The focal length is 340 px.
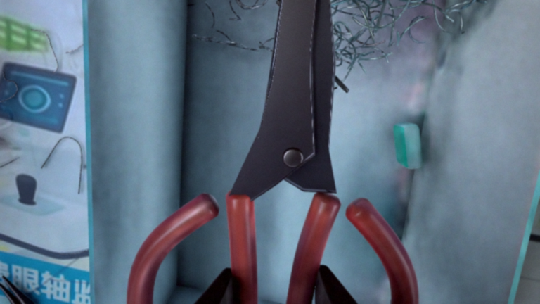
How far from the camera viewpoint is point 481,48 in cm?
15.3

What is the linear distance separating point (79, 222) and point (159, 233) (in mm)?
199

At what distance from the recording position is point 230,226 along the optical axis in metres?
0.099

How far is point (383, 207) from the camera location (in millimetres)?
223

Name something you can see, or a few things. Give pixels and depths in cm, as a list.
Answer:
- red handled scissors (271, 159): 9.3 cm
- green eraser (408, 136): 18.6 cm

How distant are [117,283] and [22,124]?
0.166m

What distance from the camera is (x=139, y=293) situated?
4.17 inches

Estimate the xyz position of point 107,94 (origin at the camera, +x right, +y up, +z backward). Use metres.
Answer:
(-0.065, 0.023, -0.135)

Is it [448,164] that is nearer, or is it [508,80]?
[508,80]

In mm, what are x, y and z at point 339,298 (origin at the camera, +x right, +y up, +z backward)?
(17, -36, -83)

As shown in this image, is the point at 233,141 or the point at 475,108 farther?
the point at 233,141

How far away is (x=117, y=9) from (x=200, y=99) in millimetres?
93

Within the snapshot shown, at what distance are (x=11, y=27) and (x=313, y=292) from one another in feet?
0.888

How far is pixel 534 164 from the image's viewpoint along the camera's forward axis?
0.116 metres

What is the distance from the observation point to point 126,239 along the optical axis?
165 mm

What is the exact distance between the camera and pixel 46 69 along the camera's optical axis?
0.786 ft

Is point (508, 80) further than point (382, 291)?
No

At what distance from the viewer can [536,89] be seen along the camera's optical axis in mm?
117
